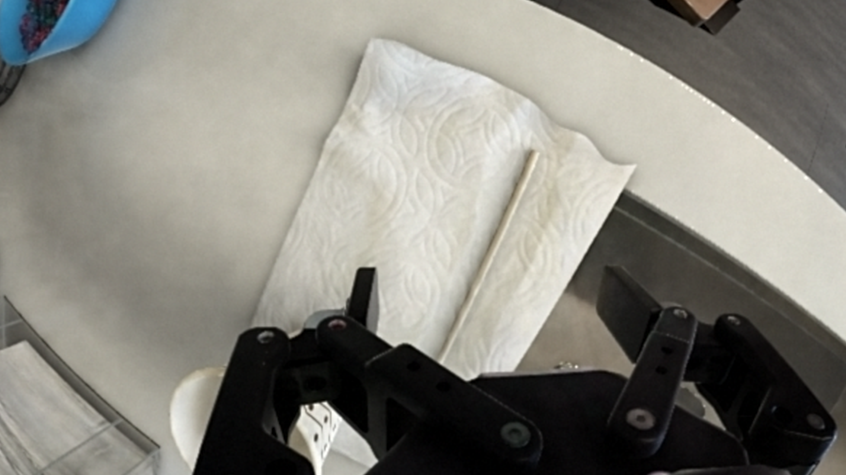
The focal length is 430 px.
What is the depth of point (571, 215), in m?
0.251
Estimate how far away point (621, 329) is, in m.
0.139
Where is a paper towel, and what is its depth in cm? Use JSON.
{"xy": [428, 159], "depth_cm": 26.1}
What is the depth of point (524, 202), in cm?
25.9
